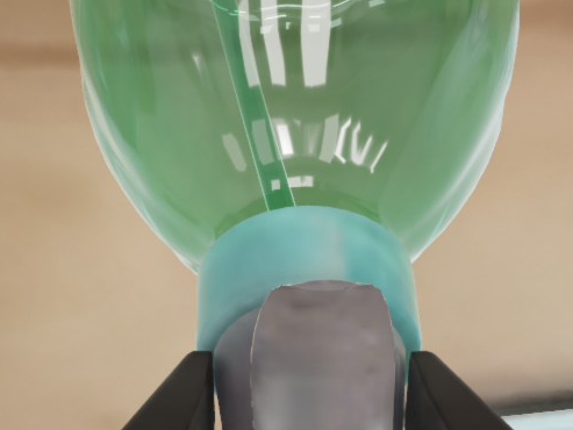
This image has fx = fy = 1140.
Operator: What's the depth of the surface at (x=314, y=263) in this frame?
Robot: 14.5 cm
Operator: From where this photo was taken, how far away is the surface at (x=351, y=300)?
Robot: 11.3 cm
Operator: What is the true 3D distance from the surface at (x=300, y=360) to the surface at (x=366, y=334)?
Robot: 0.7 cm
